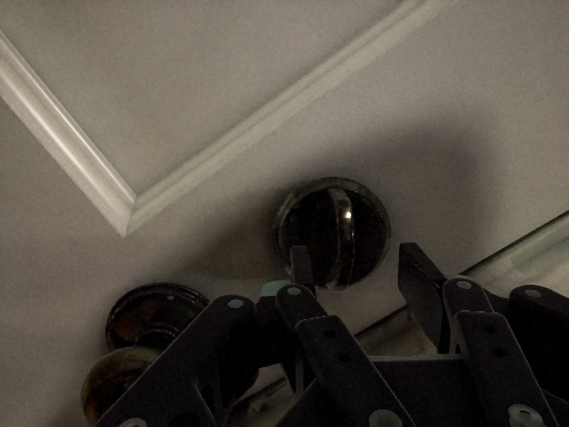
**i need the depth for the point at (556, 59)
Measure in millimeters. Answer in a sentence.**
Measured from the camera, the point at (556, 59) is 187 mm away.

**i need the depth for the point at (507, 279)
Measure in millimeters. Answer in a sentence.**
Measured from the camera, the point at (507, 279) is 212 mm away.

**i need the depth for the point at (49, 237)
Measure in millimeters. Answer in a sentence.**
Measured from the camera, the point at (49, 237) is 213 mm away.

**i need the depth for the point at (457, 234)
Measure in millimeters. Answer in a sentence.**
Measured from the camera, the point at (457, 234) is 212 mm away.

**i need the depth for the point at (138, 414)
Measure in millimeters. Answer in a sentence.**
Measured from the camera, the point at (138, 414) is 80 mm away.

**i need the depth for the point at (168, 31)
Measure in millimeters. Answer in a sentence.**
Measured from the camera, the point at (168, 31) is 198 mm away.

